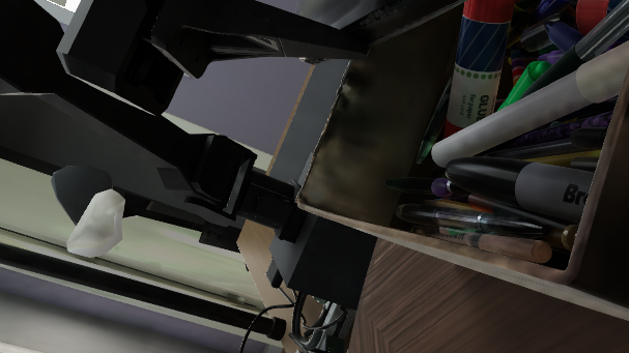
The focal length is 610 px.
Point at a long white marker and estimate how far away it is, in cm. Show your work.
Pixel: (490, 133)
Edges: (502, 108), (516, 136)
Size in pixels = √((516 - 502)² + (136 - 108)²) = 31 px
Real size ≈ 1.4 cm
Depth = focal length · real size / size in pixels = 610 · 1.4 / 31 = 27.5 cm
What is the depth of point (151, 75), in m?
0.27
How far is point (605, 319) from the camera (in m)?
0.26
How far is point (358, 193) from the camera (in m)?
0.36
